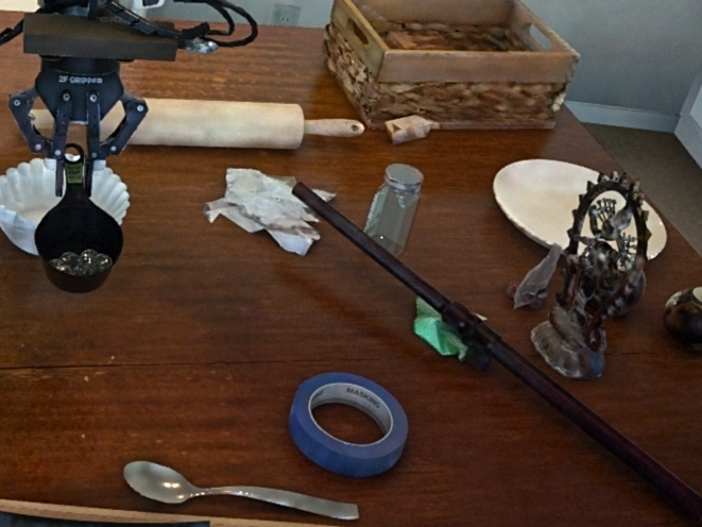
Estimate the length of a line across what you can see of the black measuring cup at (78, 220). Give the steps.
Real span: about 7.2 cm
Edge pixels: (50, 210), (122, 236)
Span in the image = sqrt((122 - 50)^2 + (236 - 210)^2) = 77 px
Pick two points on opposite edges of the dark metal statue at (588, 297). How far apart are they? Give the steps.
Real span: about 21.8 cm
Edge pixels: (562, 376), (626, 185)
Span in the image = sqrt((626 - 562)^2 + (376 - 185)^2) = 201 px
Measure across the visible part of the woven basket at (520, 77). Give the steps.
Real span: about 35.7 cm
Edge pixels: (325, 58), (575, 68)
Span in the image = sqrt((575 - 325)^2 + (68 - 58)^2) = 250 px
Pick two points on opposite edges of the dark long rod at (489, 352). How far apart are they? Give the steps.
Real span: about 52.6 cm
Edge pixels: (291, 192), (699, 521)
Span in the image = sqrt((699 - 291)^2 + (521 - 192)^2) = 524 px
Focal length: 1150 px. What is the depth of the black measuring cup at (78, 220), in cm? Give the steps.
Distance from the camera = focal length * real span / span in the image = 1150 * 7.2 / 77 = 107.5 cm
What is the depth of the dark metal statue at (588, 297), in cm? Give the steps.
Distance from the camera = focal length * real span / span in the image = 1150 * 21.8 / 201 = 124.7 cm
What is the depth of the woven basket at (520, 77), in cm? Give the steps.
Distance from the camera = focal length * real span / span in the image = 1150 * 35.7 / 250 = 164.2 cm
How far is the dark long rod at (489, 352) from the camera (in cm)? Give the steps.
Distance from the camera = focal length * real span / span in the image = 1150 * 52.6 / 524 = 115.4 cm
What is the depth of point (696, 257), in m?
1.451
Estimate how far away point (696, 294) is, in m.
1.275
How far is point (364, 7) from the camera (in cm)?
170.3
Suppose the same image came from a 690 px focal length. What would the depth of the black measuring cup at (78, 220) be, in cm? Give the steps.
Distance from the camera = focal length * real span / span in the image = 690 * 7.2 / 77 = 64.5 cm
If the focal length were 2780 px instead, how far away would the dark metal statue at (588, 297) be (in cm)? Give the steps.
Distance from the camera = focal length * real span / span in the image = 2780 * 21.8 / 201 = 301.5 cm
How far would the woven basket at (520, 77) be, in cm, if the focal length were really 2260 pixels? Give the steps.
Distance from the camera = focal length * real span / span in the image = 2260 * 35.7 / 250 = 322.7 cm
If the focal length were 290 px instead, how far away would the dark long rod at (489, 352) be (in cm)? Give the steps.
Distance from the camera = focal length * real span / span in the image = 290 * 52.6 / 524 = 29.1 cm
